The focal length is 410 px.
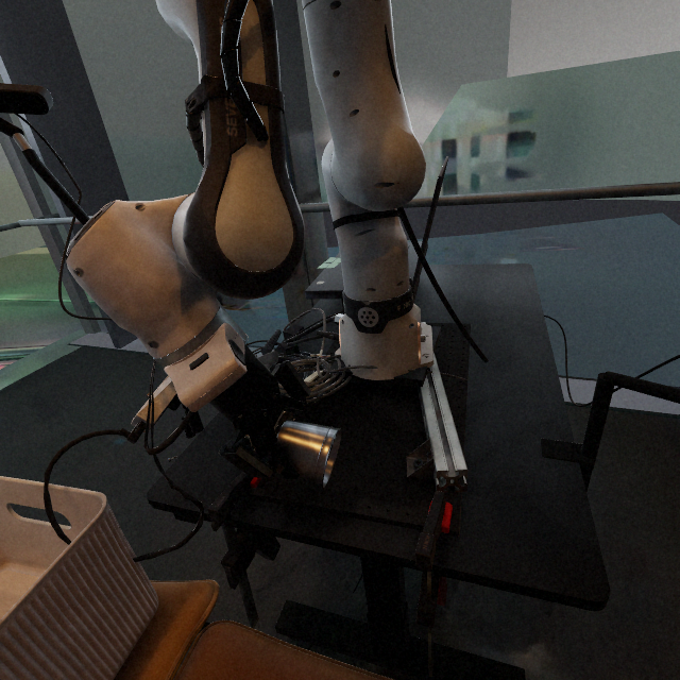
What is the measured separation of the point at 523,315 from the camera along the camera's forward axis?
97.2 cm

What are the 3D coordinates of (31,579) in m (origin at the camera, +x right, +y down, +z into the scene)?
(-0.387, 0.301, 0.508)

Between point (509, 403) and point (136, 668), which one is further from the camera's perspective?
point (509, 403)

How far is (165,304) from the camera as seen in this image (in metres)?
0.369

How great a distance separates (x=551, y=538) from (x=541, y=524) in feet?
0.063

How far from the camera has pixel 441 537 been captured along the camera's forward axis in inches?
19.22

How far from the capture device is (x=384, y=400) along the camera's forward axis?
28.53 inches

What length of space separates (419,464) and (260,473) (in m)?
0.229

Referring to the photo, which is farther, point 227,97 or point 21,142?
point 21,142

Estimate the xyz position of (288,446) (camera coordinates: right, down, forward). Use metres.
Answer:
(-0.063, 0.131, 0.495)

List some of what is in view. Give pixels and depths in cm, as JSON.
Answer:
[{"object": "steel cup", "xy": [318, 457], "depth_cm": 48.4}]

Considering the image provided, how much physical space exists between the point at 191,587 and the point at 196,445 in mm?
257

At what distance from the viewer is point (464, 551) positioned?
468 millimetres

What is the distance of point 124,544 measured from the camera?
402 mm

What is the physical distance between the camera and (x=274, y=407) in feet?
1.607

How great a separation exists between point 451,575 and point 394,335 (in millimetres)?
347

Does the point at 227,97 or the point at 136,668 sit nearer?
the point at 227,97

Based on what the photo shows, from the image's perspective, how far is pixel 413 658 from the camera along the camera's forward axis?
36.42 inches
